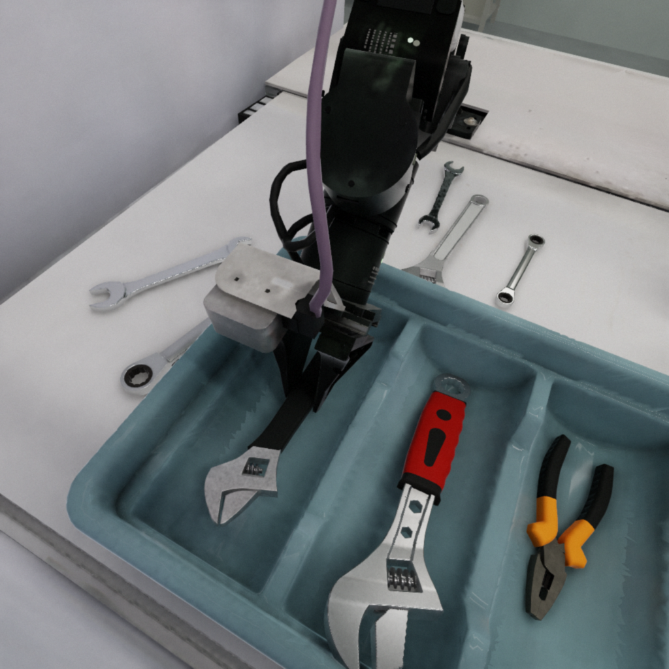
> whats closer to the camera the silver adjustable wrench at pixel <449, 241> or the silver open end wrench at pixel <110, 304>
silver open end wrench
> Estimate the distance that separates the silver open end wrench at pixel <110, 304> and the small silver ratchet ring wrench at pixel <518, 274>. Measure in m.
0.465
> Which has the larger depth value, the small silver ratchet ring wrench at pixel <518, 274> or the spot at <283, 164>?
spot at <283, 164>
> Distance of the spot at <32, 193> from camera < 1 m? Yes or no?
Yes.
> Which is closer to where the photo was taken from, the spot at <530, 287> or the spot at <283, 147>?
spot at <530, 287>
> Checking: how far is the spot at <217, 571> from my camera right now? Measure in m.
0.270
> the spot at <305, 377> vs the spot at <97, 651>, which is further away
spot at <305, 377>
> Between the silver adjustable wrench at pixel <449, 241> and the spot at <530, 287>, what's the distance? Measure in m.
0.111
